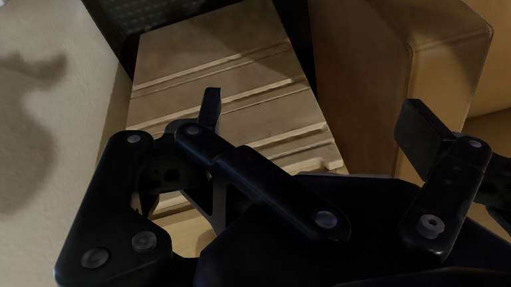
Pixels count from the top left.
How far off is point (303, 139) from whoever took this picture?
22.2 in.
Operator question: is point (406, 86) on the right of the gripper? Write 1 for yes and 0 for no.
1
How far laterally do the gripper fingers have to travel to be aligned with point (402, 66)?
6.9 in to the right.
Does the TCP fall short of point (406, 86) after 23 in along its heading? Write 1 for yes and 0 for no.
0
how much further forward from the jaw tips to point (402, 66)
10.9 in.
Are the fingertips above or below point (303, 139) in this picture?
Above.
